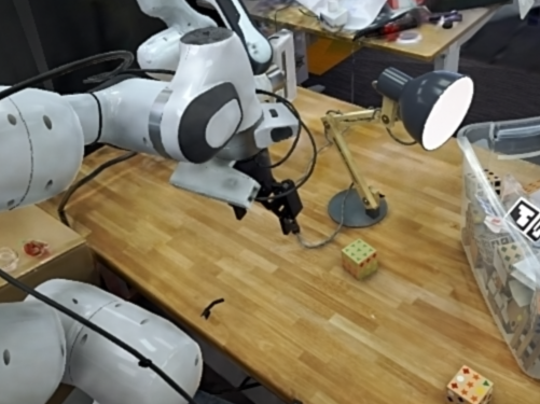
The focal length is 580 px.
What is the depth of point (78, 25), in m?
2.410
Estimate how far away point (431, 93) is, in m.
1.011
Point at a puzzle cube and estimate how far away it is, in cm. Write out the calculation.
Location: (352, 260)
Edges: (345, 269), (374, 249)
Span in pixels = sqrt((374 - 345)^2 + (269 - 249)^2) = 35 px
Actual span ≈ 8.1 cm
Depth = focal length * actual span / span in pixels = 580 * 8.1 / 35 = 134.2 cm
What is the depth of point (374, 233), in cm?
139.0
